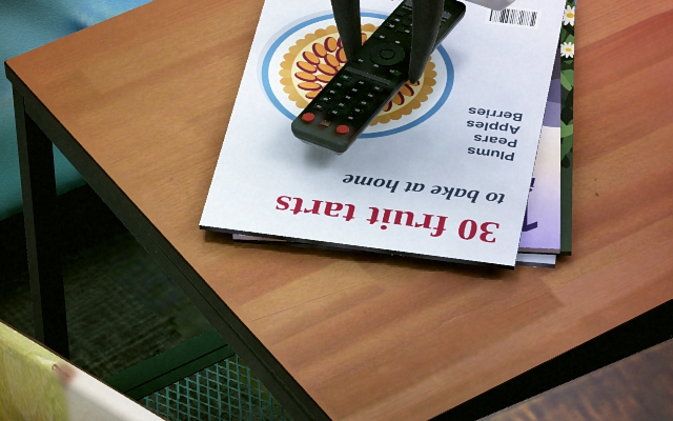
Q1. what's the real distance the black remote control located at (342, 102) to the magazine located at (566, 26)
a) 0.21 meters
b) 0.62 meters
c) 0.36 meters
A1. a

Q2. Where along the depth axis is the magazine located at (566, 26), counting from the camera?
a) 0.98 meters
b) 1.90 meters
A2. b

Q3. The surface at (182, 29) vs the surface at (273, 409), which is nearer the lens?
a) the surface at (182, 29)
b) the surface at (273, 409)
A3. a

